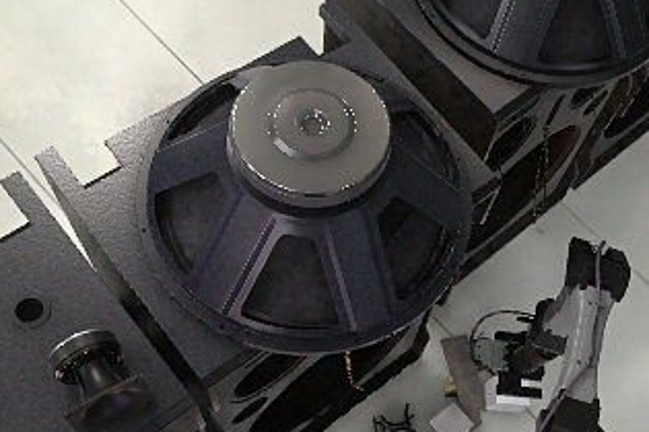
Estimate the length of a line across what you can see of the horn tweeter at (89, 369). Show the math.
True span ≈ 11.7 cm
Edge pixels: (72, 337), (116, 421)
Span in pixels = √((116 − 72)² + (421 − 337)²) = 95 px
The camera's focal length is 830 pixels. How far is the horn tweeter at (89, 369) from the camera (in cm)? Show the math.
Depth = focal length × true span / span in pixels = 830 × 11.7 / 95 = 102.2 cm
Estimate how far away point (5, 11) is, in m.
2.213
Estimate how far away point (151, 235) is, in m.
1.080
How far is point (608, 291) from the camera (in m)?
1.331
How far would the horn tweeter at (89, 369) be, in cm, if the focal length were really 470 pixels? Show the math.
Depth = focal length × true span / span in pixels = 470 × 11.7 / 95 = 57.9 cm
